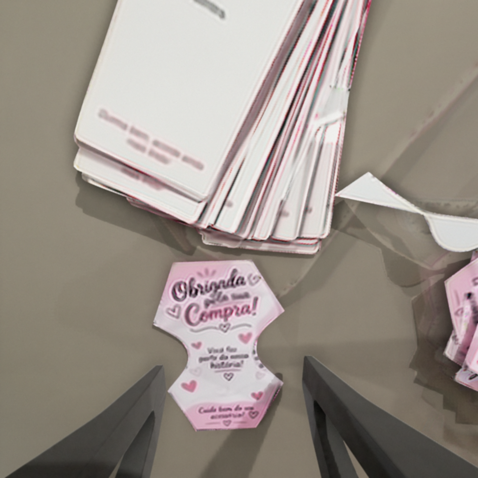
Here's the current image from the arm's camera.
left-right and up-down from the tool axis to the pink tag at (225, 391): 0.4 centimeters to the left and 1.8 centimeters down.
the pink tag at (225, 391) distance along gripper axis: 0.9 centimeters.
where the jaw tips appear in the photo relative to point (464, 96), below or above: Below.
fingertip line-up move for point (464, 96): 7.5 centimeters to the right and 9.8 centimeters up.
